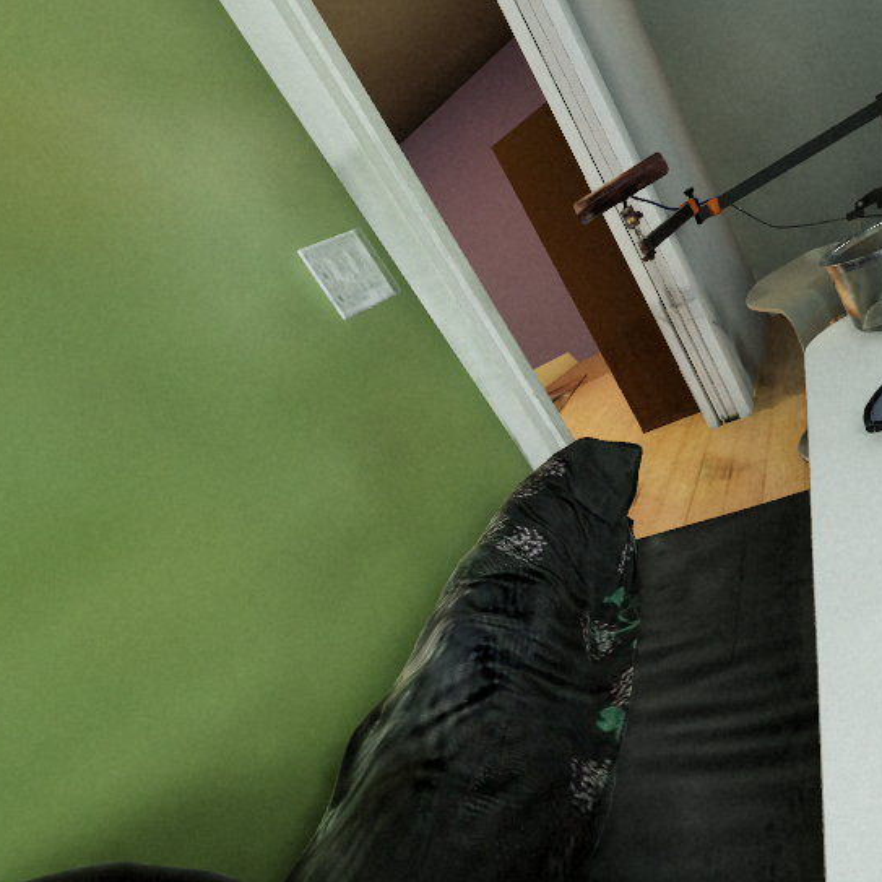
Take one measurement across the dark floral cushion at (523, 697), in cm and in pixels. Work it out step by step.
Actual size ~ 29.1 cm
Opposite edges: (414, 646), (622, 744)
Size in pixels = sqrt((622 - 414)**2 + (744 - 646)**2) = 230 px
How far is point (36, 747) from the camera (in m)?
0.549
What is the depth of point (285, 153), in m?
1.024
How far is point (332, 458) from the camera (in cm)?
90.1
